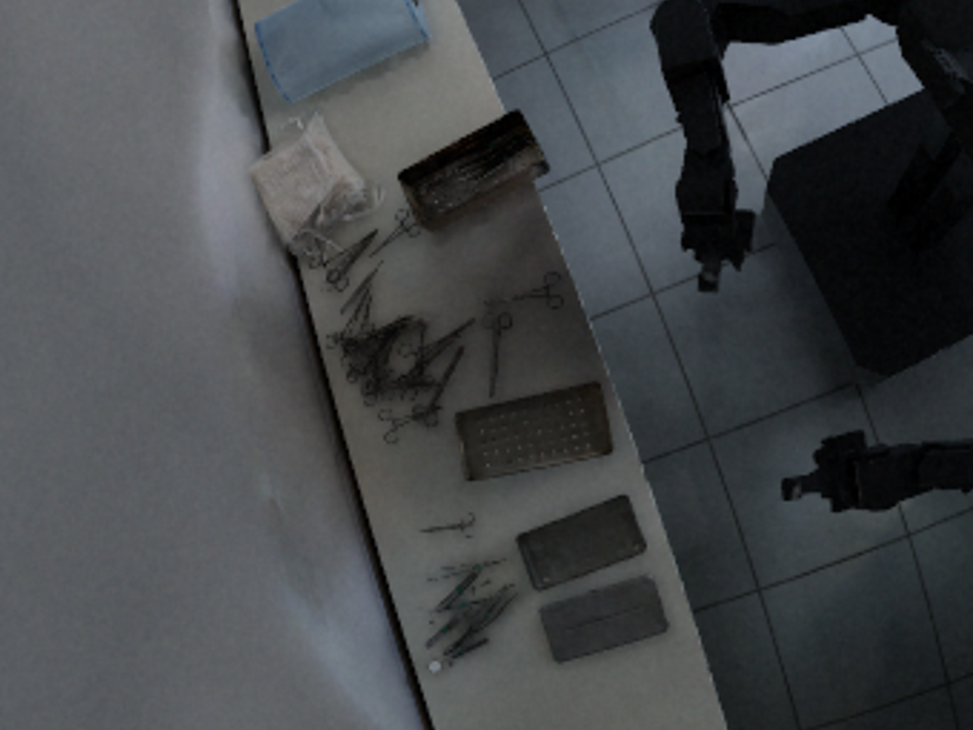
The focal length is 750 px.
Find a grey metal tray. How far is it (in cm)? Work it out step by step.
Pixel: (573, 542)
Endpoints: (523, 564), (637, 522)
Span in pixels = √((637 - 523)² + (564 - 522)²) = 121 px
True span ≈ 20.4 cm
Distance = focal length · true span / span in pixels = 750 · 20.4 / 121 = 126.4 cm
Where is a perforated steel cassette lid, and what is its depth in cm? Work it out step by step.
Pixel: (548, 425)
Endpoints: (457, 446), (609, 416)
Span in pixels = √((609 - 457)² + (446 - 416)²) = 155 px
True span ≈ 27.1 cm
Distance = focal length · true span / span in pixels = 750 · 27.1 / 155 = 131.1 cm
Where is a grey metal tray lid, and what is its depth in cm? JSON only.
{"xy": [639, 619], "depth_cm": 113.8}
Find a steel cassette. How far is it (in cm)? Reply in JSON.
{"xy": [442, 164], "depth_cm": 140.7}
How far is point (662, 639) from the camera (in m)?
1.129
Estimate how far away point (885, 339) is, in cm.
152.8
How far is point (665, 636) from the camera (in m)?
1.128
